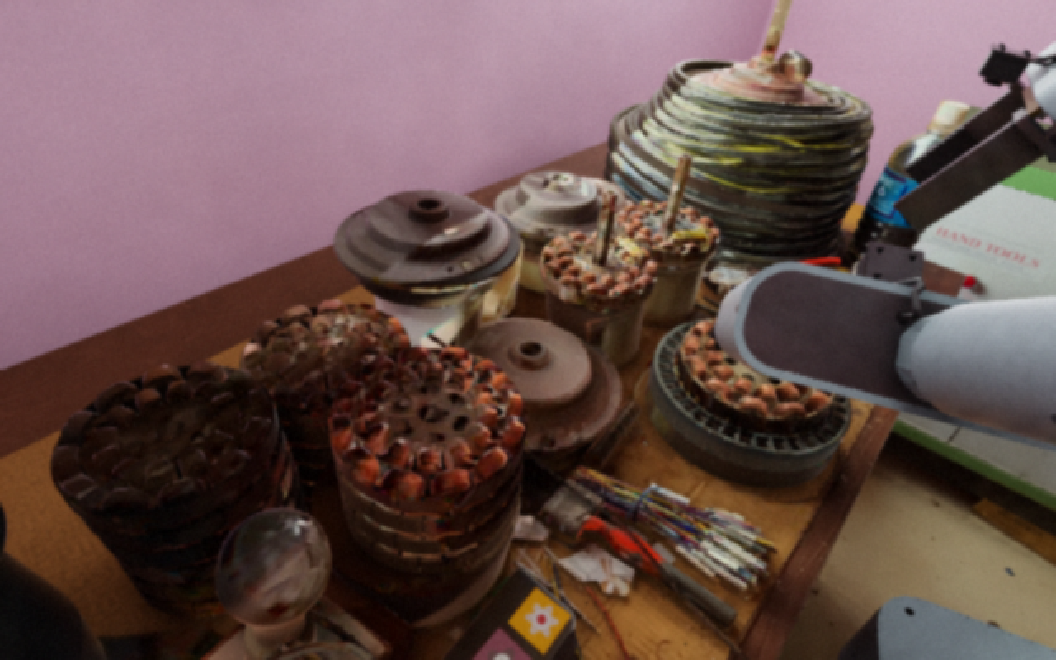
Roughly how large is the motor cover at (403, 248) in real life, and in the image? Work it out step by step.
Physical size ≈ 16.5 cm
Edge pixels: (333, 248), (520, 248)
Apparent size = 520 - 333 = 187 px
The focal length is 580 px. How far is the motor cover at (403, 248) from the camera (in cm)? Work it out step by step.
Distance from the camera = focal length · physical size / apparent size = 580 · 16.5 / 187 = 51.2 cm
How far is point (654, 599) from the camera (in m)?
0.417
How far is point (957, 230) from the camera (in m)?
1.124
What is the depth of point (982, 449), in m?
1.271
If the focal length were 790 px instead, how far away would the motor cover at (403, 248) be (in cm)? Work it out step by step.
Distance from the camera = focal length · physical size / apparent size = 790 · 16.5 / 187 = 69.7 cm
